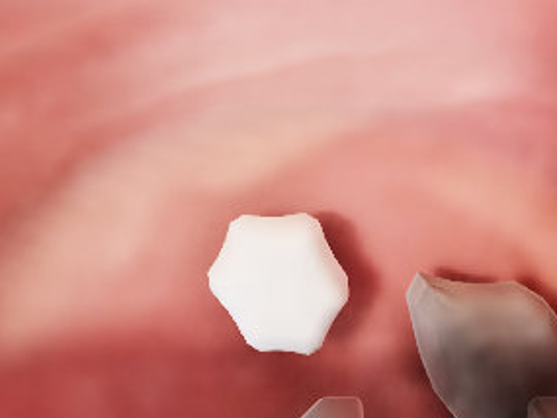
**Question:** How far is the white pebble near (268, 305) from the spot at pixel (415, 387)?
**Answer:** ~2.4 cm

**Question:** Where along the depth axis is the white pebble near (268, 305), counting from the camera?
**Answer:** ~10.4 cm

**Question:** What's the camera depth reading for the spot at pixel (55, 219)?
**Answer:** ~11.2 cm

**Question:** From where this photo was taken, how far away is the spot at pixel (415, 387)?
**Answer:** ~11.8 cm

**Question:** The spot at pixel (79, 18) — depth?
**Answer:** ~8.7 cm

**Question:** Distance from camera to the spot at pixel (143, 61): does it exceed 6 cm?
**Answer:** yes

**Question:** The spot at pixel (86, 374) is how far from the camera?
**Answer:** ~11.5 cm

